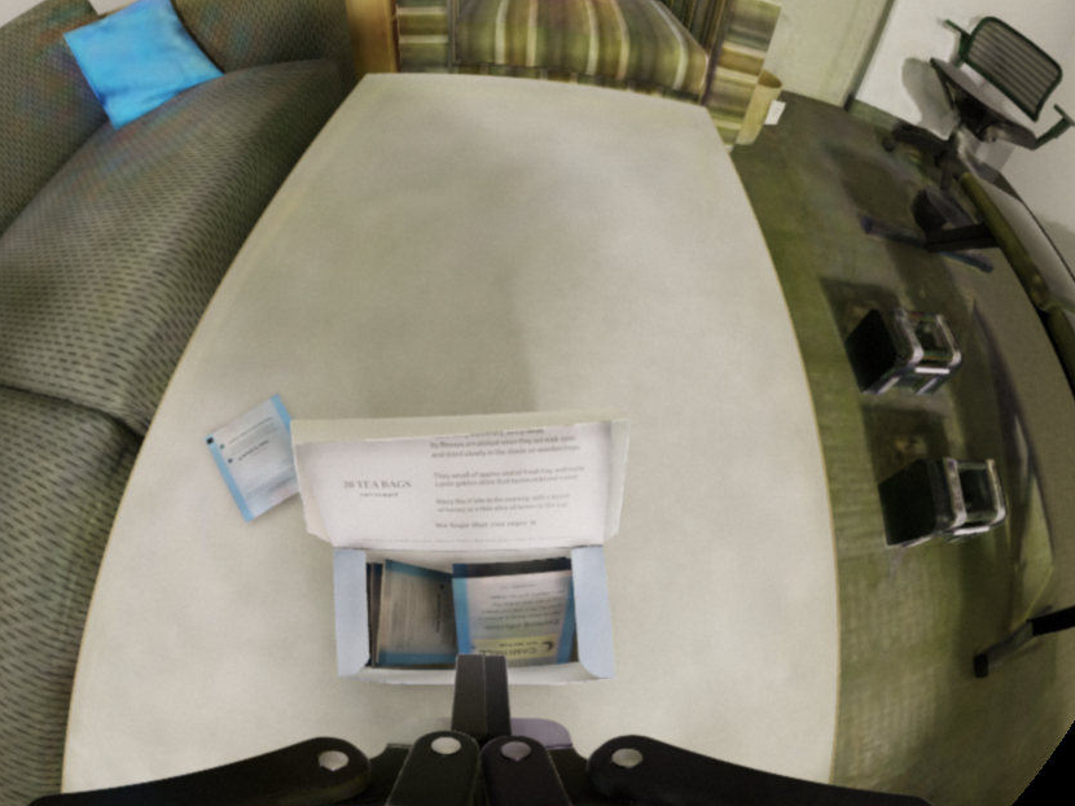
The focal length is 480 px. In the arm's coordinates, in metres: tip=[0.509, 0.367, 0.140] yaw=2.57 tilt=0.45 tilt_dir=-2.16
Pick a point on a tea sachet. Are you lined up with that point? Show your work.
Tea sachet: pixel (250, 452)
Where the gripper would land: (480, 658)
Error right in the picture ≈ -0.168 m
Error up in the picture ≈ 0.128 m
Picture right, in the arm's axes = (cos(yaw), sin(yaw)) = (cos(2.57), sin(2.57)) = (-0.841, 0.541)
Picture up, in the arm's axes = (-sin(yaw), cos(yaw)) = (-0.541, -0.841)
Move = error right × picture right + error up × picture up = -0.168 × (-0.841, 0.541) + 0.128 × (-0.541, -0.841) = (0.072, -0.199) m
New position = tip + move = (0.509, 0.367) + (0.072, -0.199) = (0.581, 0.168) m
Length of the move = √(0.072² + (-0.199)²) = 0.212 m
Lined up (within 0.02 m)? 0.212 ≥ 0.02, so no
